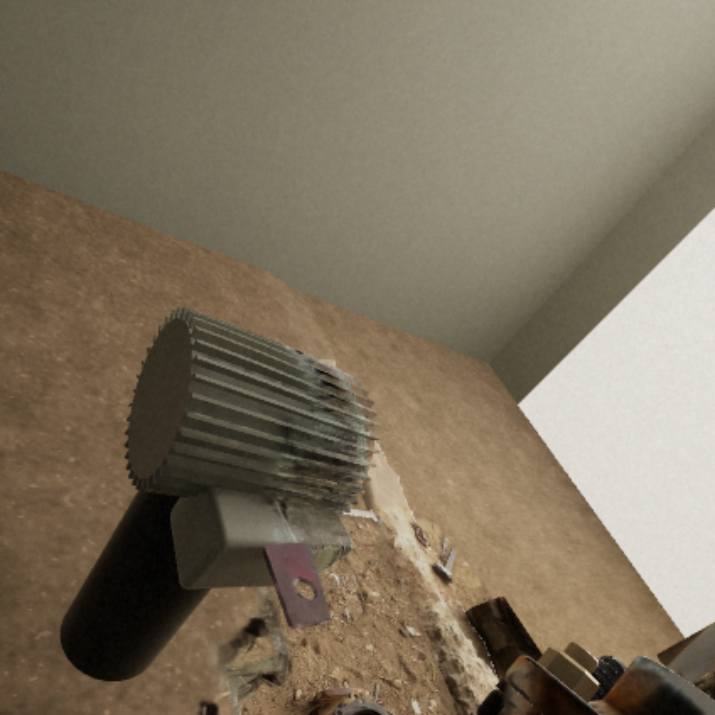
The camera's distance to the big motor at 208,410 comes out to 73.2 cm.
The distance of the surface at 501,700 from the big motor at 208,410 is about 63.9 cm.
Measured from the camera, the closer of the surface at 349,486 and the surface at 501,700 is the surface at 501,700.
